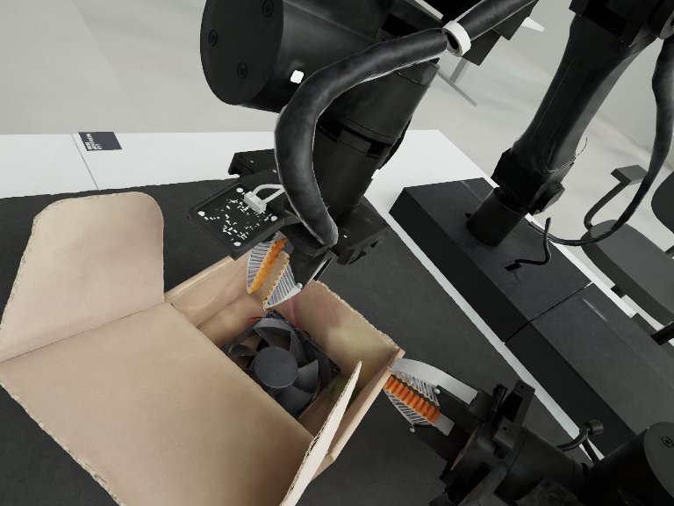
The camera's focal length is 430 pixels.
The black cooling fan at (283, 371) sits 39.0 centimeters from the camera.
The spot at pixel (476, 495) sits 28.7 centimeters from the camera.
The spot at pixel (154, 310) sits 30.7 centimeters from the camera.
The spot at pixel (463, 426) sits 33.0 centimeters from the camera.
